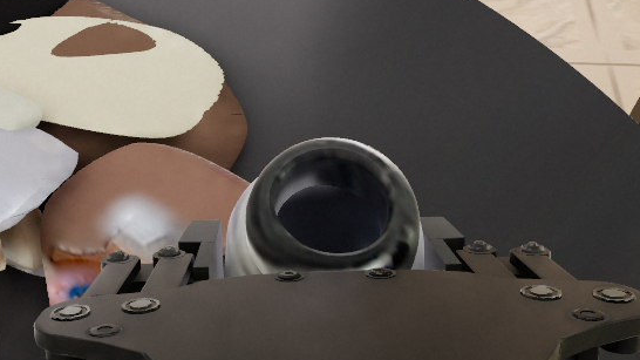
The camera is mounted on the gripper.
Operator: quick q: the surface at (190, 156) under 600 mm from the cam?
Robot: Yes.
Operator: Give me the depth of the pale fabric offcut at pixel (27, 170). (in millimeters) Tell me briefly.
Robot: About 296 mm.
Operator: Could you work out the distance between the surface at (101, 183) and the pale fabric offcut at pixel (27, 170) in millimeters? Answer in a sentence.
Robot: They're about 36 mm apart.
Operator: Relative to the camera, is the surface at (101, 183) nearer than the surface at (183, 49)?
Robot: Yes.
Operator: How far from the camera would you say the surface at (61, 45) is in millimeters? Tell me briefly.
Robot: About 382 mm from the camera.
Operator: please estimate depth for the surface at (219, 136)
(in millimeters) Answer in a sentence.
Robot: The camera is 379 mm from the surface at (219, 136).
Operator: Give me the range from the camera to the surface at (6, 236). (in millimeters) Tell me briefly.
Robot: Somewhere near 320 mm.
